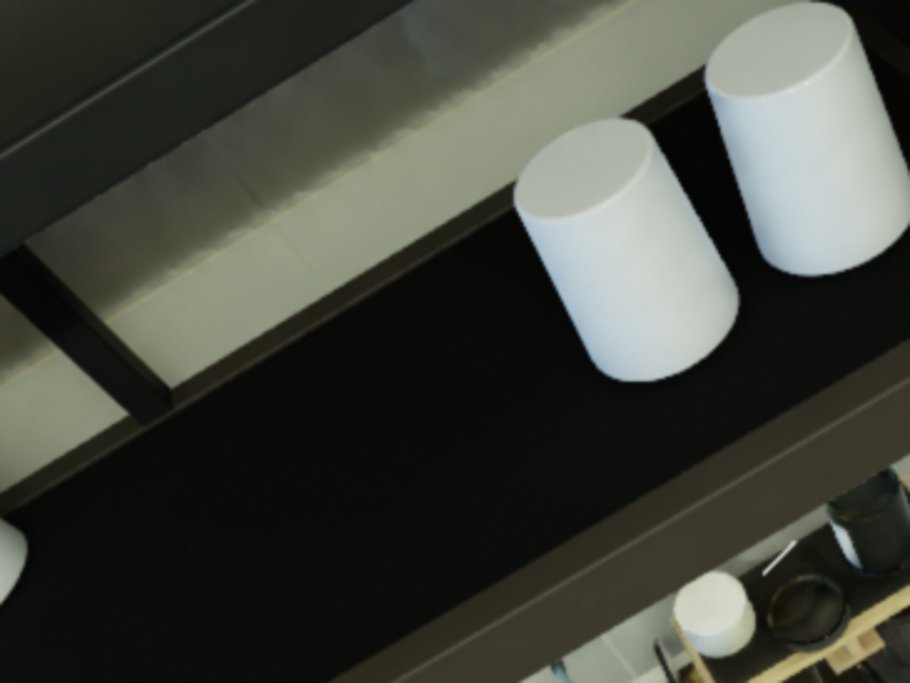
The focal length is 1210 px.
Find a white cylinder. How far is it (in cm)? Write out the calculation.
Pixel: (574, 195)
Opposite edges: (567, 132), (687, 368)
Apparent span = sqrt((687 - 567)^2 + (368 - 132)^2) = 265 px
Physical span ≈ 13.4 cm
Depth = focal length * physical span / apparent span = 1210 * 13.4 / 265 = 61.2 cm
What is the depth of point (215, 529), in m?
0.718
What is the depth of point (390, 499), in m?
0.672
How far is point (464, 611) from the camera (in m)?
0.594
